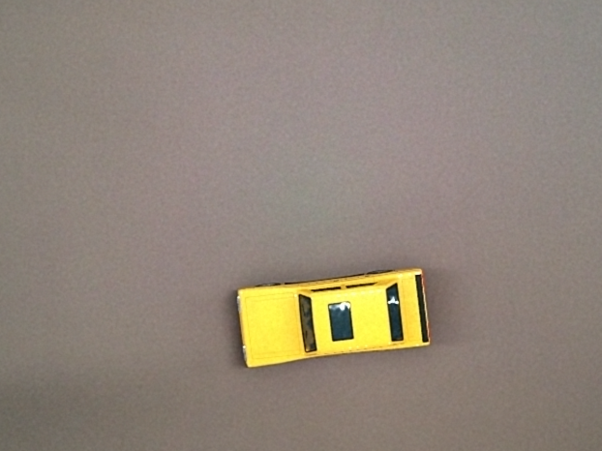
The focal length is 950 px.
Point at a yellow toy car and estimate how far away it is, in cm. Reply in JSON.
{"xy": [314, 331], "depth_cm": 53.6}
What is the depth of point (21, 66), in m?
0.564
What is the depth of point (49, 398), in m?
0.569
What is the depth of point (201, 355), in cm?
57.2
